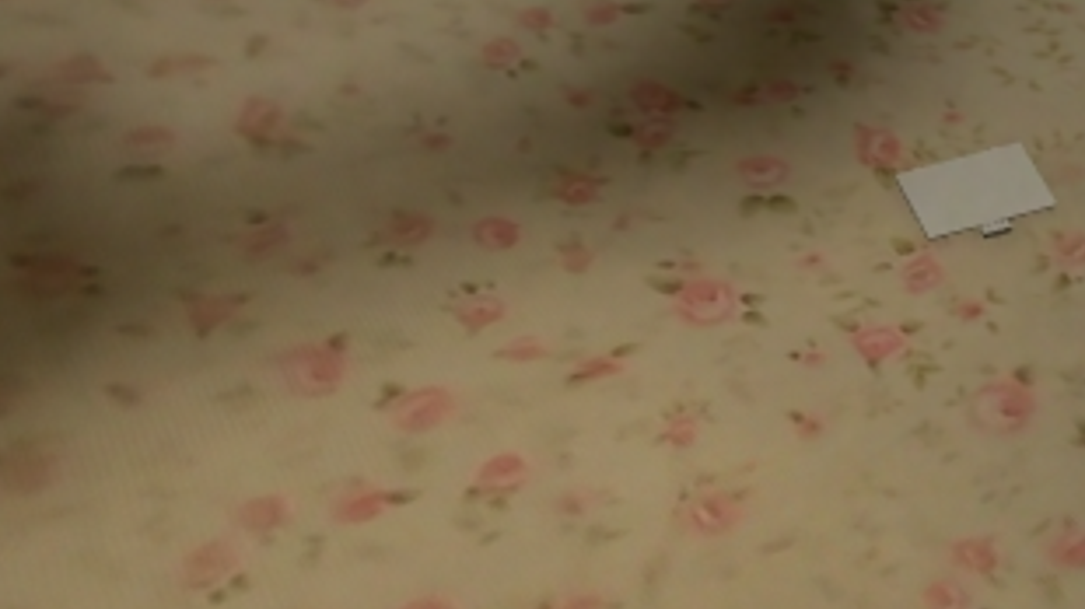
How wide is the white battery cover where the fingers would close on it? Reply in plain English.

2 inches or so.

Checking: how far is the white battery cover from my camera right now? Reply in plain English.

25 inches, roughly.

